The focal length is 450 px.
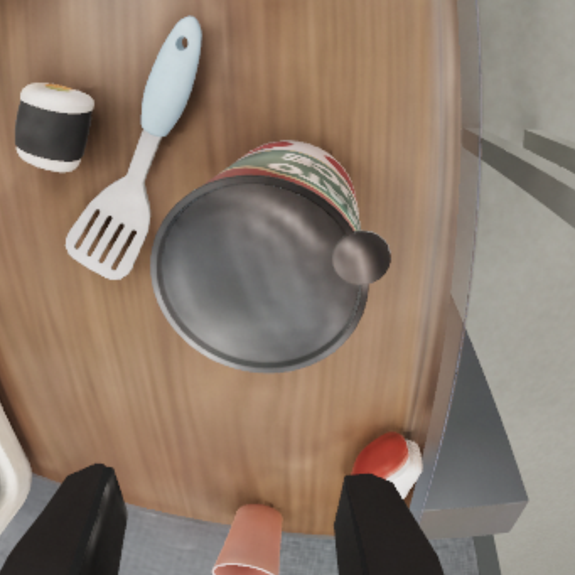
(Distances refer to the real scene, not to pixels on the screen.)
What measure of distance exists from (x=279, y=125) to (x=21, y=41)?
13.7 cm

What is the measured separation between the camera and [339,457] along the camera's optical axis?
261 millimetres

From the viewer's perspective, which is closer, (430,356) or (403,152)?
(403,152)

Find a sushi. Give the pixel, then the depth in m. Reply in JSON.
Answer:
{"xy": [59, 117], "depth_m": 0.154}

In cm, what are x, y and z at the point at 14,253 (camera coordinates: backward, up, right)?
(-22.3, 1.3, -15.5)

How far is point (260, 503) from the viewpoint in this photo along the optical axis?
0.962ft

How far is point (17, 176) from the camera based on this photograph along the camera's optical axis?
200mm

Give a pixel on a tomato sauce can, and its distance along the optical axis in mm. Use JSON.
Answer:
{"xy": [235, 262], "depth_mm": 127}

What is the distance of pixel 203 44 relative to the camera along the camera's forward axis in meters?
0.162

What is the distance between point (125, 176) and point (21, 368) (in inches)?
6.73

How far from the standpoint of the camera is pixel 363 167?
180 millimetres

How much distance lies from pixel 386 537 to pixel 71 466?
30.9cm

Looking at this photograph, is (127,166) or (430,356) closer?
(127,166)

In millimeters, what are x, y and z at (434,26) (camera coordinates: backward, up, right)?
(-149, 100, 61)

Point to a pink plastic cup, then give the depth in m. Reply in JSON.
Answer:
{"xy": [243, 555], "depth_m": 0.249}

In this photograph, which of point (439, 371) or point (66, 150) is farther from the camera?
point (439, 371)

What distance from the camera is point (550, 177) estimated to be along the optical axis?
0.461 meters

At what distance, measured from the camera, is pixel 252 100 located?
0.171 meters

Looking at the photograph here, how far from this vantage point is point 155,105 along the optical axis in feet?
0.541

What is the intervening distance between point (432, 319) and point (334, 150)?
0.094m
